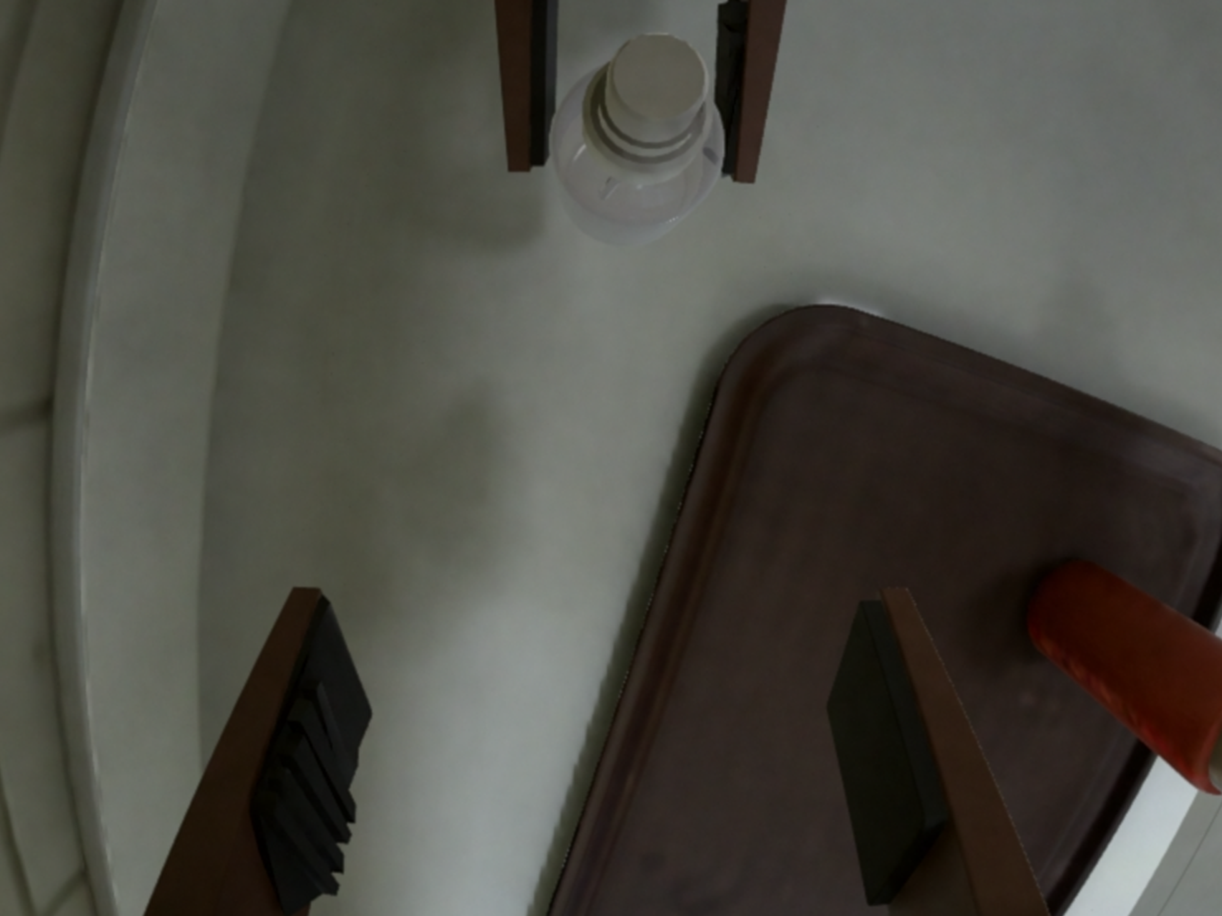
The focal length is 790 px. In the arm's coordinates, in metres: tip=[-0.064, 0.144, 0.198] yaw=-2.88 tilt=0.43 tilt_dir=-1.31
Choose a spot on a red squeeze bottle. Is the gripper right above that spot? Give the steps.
Red squeeze bottle: pixel (1140, 655)
Spot straight below the gripper: (605, 427)
Offset right in the picture: about 0.206 m
Offset up in the picture: about -0.073 m
Picture right, in the arm's axes = (cos(yaw), sin(yaw)) = (cos(-2.88), sin(-2.88)) = (-0.966, -0.259)
Picture up, in the arm's axes = (-sin(yaw), cos(yaw)) = (0.259, -0.966)
Move = offset right * picture right + offset up * picture up = 0.206 * (-0.966, -0.259) + (-0.073) * (0.259, -0.966) = (-0.218, 0.017) m
New position = tip + move = (-0.064, 0.144) + (-0.218, 0.017) = (-0.282, 0.161) m
Length of the move = sqrt((-0.218)^2 + 0.017^2) = 0.219 m
Lined up (within 0.02 m)? 0.219 >= 0.02, so no
